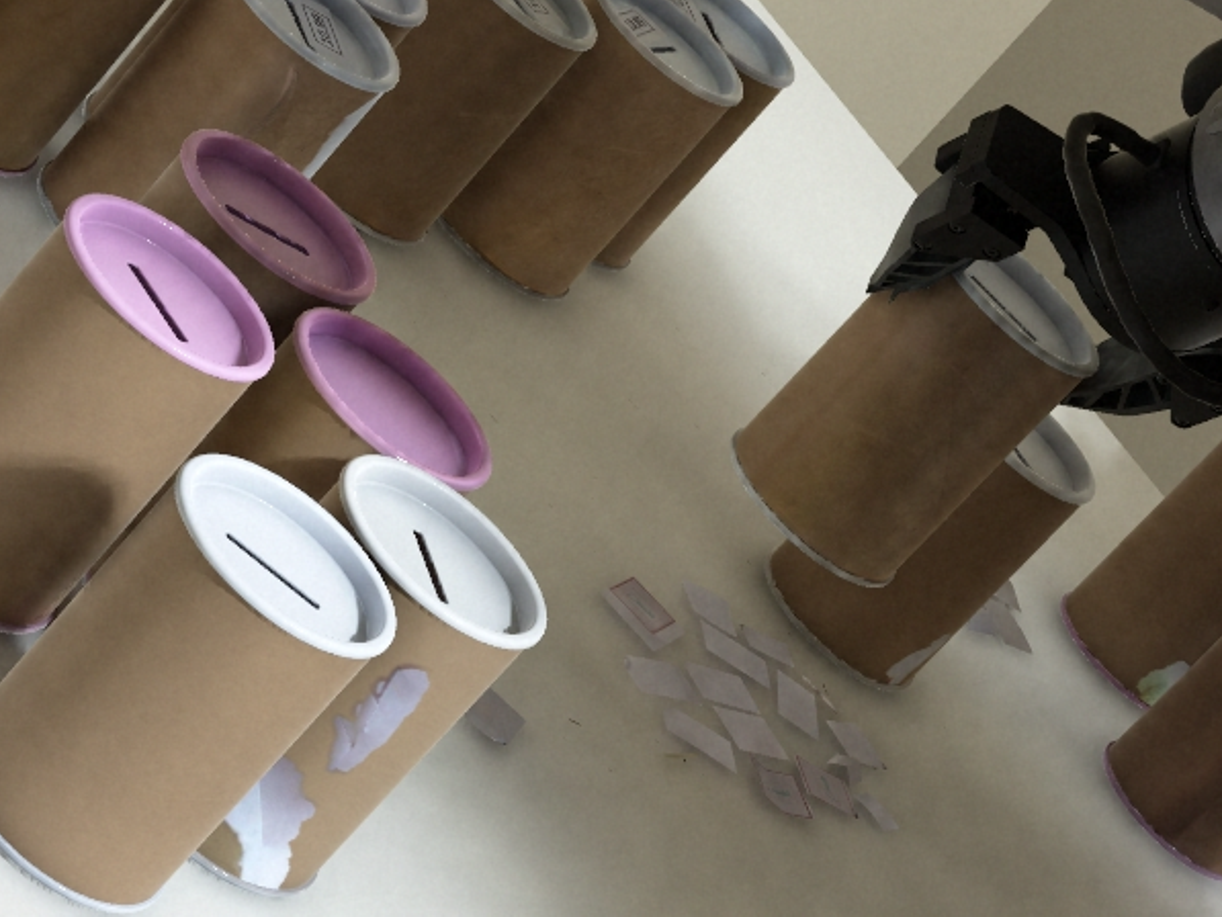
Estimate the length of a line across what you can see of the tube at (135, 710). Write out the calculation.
True size: about 6.9 cm
Endpoints: (45, 630), (239, 802)
Size in the image = sqrt((239 - 45)^2 + (802 - 630)^2) = 259 px
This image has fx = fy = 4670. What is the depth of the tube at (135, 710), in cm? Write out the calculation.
Distance = focal length * true size / size in the image = 4670 * 6.9 / 259 = 124.4 cm
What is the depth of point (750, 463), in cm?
155.6
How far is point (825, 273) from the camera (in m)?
2.06
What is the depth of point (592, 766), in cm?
152.7
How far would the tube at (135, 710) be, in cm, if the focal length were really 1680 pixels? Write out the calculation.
Distance = focal length * true size / size in the image = 1680 * 6.9 / 259 = 44.8 cm
